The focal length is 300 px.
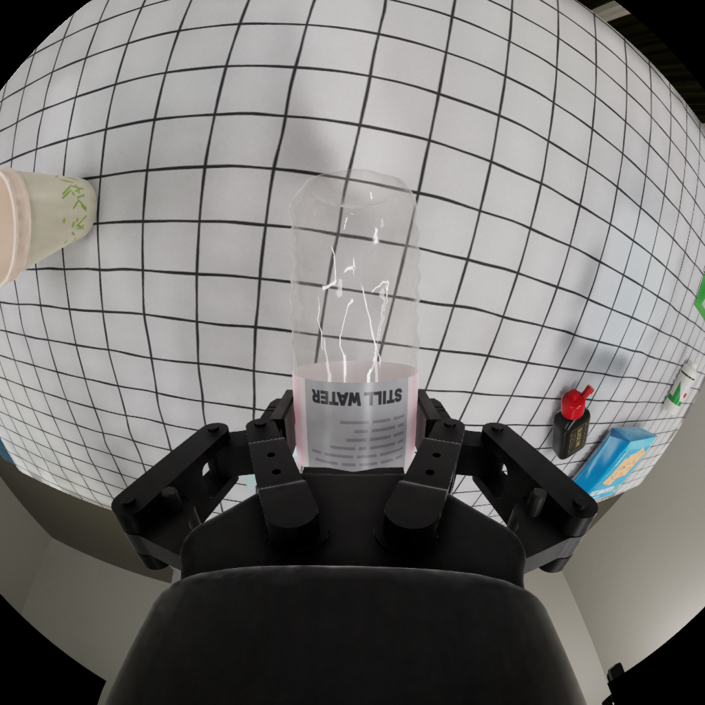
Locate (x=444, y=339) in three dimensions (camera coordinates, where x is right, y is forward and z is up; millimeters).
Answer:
(73, 233, 10)

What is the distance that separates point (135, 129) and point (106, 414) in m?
0.272

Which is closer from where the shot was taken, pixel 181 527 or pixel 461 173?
pixel 181 527

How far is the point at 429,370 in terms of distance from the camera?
0.805 feet

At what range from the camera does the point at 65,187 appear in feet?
0.370

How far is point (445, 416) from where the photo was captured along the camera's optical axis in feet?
0.420

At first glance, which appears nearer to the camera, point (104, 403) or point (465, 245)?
point (465, 245)

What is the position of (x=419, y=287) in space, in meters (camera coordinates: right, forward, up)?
(0.048, 0.211, 0.047)

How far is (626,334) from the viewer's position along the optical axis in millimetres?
249

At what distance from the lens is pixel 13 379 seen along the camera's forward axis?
210 mm

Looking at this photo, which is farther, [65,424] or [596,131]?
[65,424]

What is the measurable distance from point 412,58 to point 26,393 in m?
0.528

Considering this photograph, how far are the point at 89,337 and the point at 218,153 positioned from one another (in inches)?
7.76

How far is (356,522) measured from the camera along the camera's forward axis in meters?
0.065

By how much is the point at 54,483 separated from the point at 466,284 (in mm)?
676

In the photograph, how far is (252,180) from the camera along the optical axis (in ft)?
0.544

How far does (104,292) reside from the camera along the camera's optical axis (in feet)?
0.612

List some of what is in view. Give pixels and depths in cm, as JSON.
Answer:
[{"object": "black bottle", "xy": [565, 440], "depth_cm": 27.5}, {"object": "blue cookie package", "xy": [606, 458], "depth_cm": 31.3}, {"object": "clear plastic water bottle", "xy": [345, 243], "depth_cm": 10.7}, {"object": "white bottle", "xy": [684, 383], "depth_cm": 28.4}]
